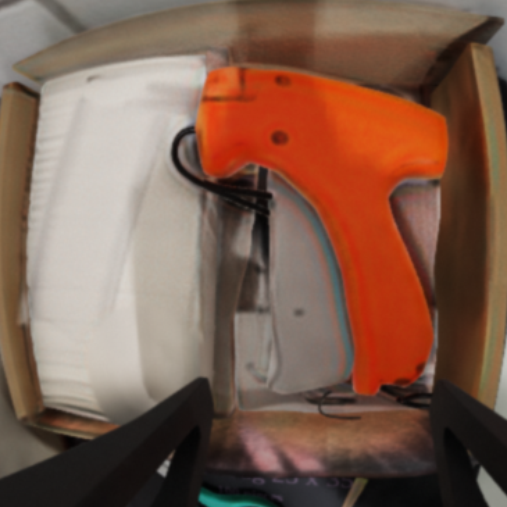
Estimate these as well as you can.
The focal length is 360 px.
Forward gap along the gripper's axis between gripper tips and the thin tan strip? 2.7 cm
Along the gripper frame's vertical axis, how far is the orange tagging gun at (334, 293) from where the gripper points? up: 1.5 cm
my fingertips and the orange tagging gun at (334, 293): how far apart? 4.1 cm
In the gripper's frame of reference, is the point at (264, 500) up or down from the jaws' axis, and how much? down: 11.6 cm
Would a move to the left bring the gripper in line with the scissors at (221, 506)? yes
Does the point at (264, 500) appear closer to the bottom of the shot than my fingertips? yes
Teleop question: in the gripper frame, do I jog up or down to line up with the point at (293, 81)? up
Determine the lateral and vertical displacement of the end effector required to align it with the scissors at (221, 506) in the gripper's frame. left: 5.5 cm / down: 12.0 cm
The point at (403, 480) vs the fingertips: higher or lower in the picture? lower
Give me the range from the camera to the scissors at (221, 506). 17.2 cm
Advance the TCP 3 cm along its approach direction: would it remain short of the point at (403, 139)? yes
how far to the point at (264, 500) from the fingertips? 12.3 cm
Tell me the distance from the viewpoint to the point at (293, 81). 11.5 cm
